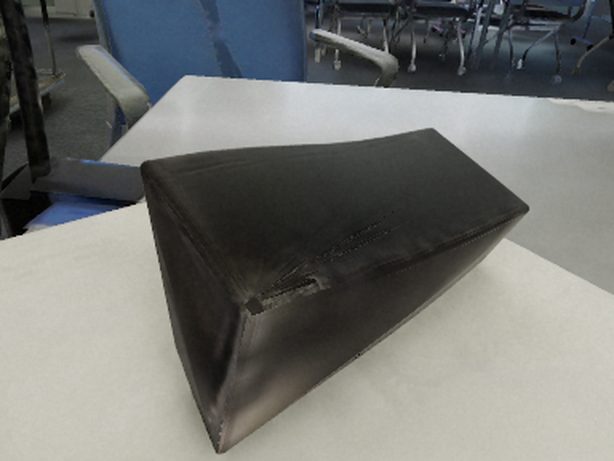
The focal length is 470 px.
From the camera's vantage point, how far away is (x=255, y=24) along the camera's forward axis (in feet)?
3.337

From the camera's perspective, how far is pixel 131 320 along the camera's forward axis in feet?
0.488

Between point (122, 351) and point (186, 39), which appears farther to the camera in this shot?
point (186, 39)

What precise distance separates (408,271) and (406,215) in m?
0.019

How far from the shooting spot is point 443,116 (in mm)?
362

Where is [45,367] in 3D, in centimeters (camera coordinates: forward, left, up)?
(13.0, 7.5, -3.9)

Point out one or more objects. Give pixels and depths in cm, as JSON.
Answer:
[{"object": "black box", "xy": [266, 247], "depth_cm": 10.3}]

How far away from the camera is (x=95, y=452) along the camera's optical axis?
11.0 centimetres

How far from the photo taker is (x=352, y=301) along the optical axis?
0.112m

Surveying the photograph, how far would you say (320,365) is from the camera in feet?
0.398

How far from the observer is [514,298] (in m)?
0.176

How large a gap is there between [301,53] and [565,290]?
3.287 ft

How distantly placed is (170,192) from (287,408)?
65mm

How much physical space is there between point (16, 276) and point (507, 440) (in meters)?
0.165

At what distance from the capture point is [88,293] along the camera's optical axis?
0.158 metres

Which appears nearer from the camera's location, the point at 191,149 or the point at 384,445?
the point at 384,445

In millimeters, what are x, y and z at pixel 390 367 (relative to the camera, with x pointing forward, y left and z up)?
(143, -25, -41)

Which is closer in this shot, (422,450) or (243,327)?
(243,327)
